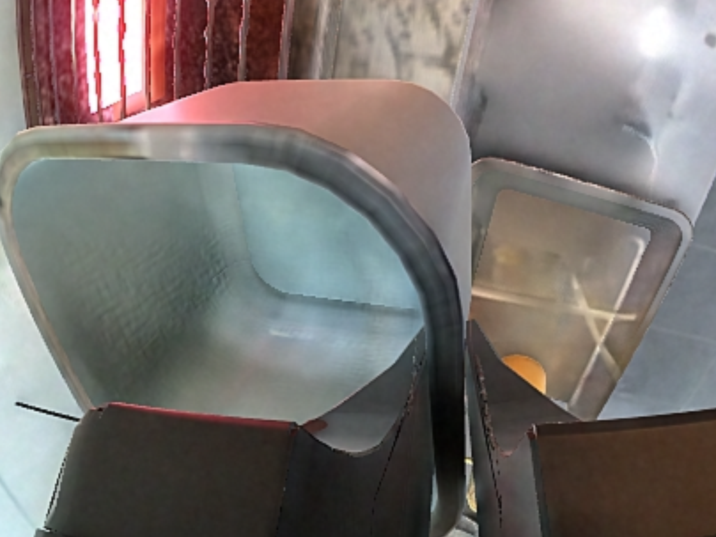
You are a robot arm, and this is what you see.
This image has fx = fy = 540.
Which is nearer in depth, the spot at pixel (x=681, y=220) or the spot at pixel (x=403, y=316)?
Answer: the spot at pixel (x=403, y=316)
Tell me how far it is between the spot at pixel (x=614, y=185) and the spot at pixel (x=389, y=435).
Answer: 0.448 m
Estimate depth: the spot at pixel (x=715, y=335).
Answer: 1.325 m
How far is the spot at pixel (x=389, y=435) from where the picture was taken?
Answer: 0.073 m
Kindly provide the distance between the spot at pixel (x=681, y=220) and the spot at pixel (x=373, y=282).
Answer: 0.348 m
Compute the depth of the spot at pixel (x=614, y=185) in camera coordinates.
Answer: 0.446 m
